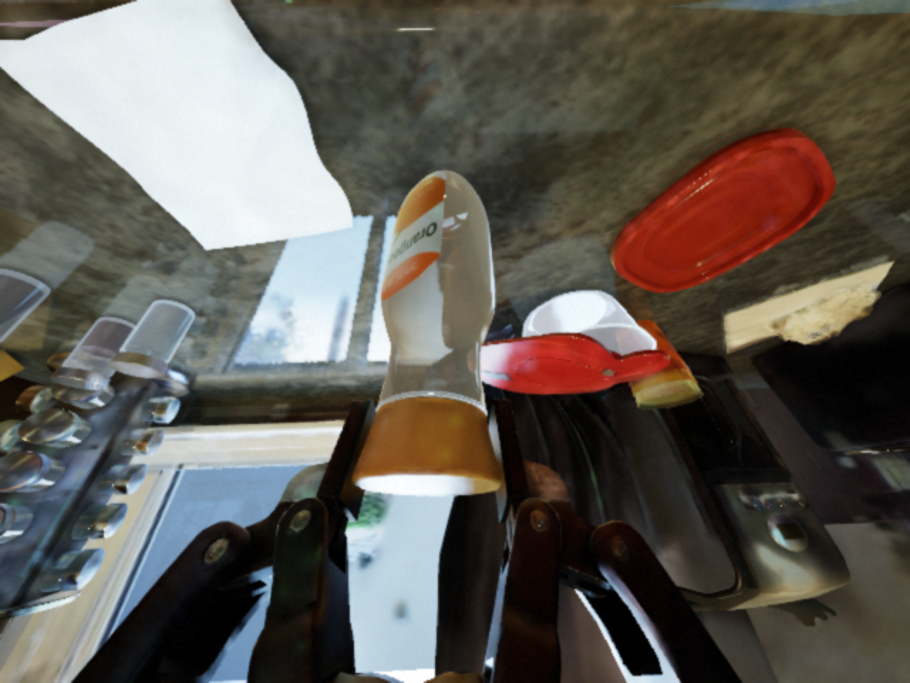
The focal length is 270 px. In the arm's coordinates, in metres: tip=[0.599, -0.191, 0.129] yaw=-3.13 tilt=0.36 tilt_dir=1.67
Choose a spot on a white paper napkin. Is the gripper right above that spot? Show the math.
White paper napkin: at (242, 168)
Where the gripper would land: (435, 204)
Gap right in the image: about -0.153 m
Gap up in the image: about 0.004 m
Image right, in the arm's axes = (cos(yaw), sin(yaw)) = (cos(-3.13), sin(-3.13)) = (-1.000, -0.012)
Image up, in the arm's axes = (-sin(yaw), cos(yaw)) = (0.012, -1.000)
Move = gap right * image right + gap up * image up = -0.153 * (-1.000, -0.012) + 0.004 * (0.012, -1.000) = (0.153, -0.002) m
Goal = tip + move = (0.599, -0.191) + (0.153, -0.002) = (0.752, -0.193) m
Distance to move = sqrt(0.153^2 + (-0.002)^2) = 0.153 m
Lined up (within 0.02 m)? 0.153 >= 0.02, so no
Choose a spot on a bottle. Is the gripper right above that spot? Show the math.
Bottle: at (423, 312)
Where the gripper would land: (435, 204)
Gap right in the image: about -0.004 m
Gap up in the image: about 0.025 m (measured in the arm's xy plane; from this camera angle, the point appears below the landing spot)
Image right, in the arm's axes = (cos(yaw), sin(yaw)) = (cos(-3.13), sin(-3.13)) = (-1.000, -0.012)
Image up, in the arm's axes = (-sin(yaw), cos(yaw)) = (0.012, -1.000)
Move = gap right * image right + gap up * image up = -0.004 * (-1.000, -0.012) + 0.025 * (0.012, -1.000) = (0.004, -0.025) m
Goal = tip + move = (0.599, -0.191) + (0.004, -0.025) = (0.603, -0.216) m
Distance to move = sqrt(0.004^2 + (-0.025)^2) = 0.025 m
Lined up (within 0.02 m)? 0.025 >= 0.02, so no
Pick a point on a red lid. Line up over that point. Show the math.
Red lid: at (721, 221)
Where the gripper would land: (435, 204)
Gap right in the image: about 0.280 m
Gap up in the image: about -0.051 m
Image right, in the arm's axes = (cos(yaw), sin(yaw)) = (cos(-3.13), sin(-3.13)) = (-1.000, -0.012)
Image up, in the arm's axes = (-sin(yaw), cos(yaw)) = (0.012, -1.000)
Move = gap right * image right + gap up * image up = 0.280 * (-1.000, -0.012) + (-0.051) * (0.012, -1.000) = (-0.281, 0.048) m
Goal = tip + move = (0.599, -0.191) + (-0.281, 0.048) = (0.318, -0.143) m
Distance to move = sqrt((-0.281)^2 + 0.048^2) = 0.285 m
Lined up before the move (within 0.02 m)? 0.285 >= 0.02, so no
